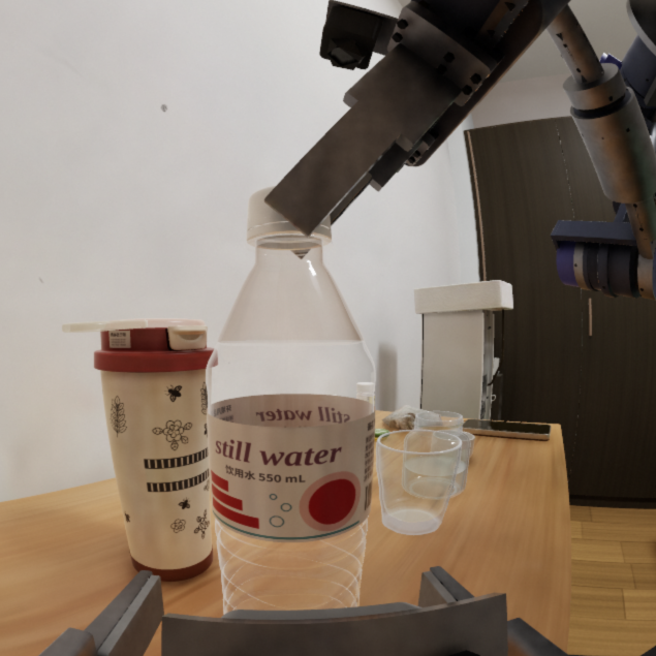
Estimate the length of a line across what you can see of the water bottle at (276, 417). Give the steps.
True size ≈ 5.6 cm
Endpoints: (206, 419), (374, 415)
Apparent size = √((374 − 206)² + (419 − 415)²) = 168 px
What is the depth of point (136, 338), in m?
0.226
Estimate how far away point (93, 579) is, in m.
0.223
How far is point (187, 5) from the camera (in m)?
0.501
